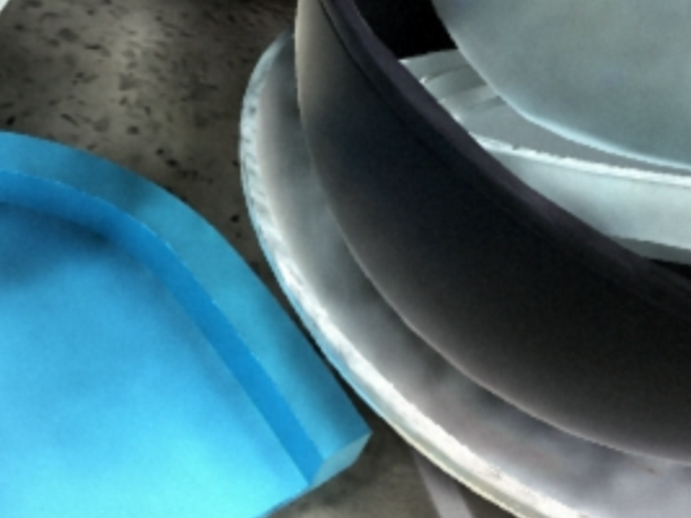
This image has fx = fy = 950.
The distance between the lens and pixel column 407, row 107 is 14.1 centimeters.
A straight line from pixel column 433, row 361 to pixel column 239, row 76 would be 10.4 centimeters long.
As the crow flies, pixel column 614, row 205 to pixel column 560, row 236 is 0.8 centimeters.
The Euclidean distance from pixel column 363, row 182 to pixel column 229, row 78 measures 11.1 centimeters.
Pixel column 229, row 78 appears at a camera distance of 25.9 centimeters.
